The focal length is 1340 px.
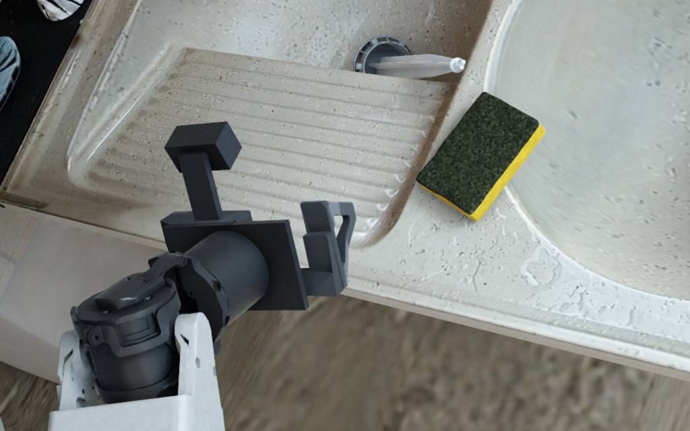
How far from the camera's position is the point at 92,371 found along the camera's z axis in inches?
32.90

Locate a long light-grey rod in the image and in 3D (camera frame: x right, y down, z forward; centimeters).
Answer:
(370, 54), at (3.1, -19.8, 165.2)

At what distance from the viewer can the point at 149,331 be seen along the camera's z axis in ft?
2.665

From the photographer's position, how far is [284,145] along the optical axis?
145.6 cm

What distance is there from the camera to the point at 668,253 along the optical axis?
1344mm

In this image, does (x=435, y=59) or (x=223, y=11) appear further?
(x=223, y=11)

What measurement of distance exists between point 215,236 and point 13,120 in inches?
29.45

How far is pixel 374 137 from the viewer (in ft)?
4.639

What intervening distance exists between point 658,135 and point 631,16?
0.424 ft

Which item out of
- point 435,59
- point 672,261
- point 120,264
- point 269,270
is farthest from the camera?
point 120,264

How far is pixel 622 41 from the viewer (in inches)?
55.98

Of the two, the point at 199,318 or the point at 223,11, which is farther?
the point at 223,11

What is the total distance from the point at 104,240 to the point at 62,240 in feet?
0.316

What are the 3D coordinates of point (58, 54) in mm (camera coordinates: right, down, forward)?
(-343, -193, 1606)

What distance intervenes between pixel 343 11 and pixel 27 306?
0.765 m

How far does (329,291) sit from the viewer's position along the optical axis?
0.930m

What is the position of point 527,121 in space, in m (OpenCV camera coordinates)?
(0.170, -0.087, 1.247)

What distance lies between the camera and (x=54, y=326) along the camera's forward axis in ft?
7.147
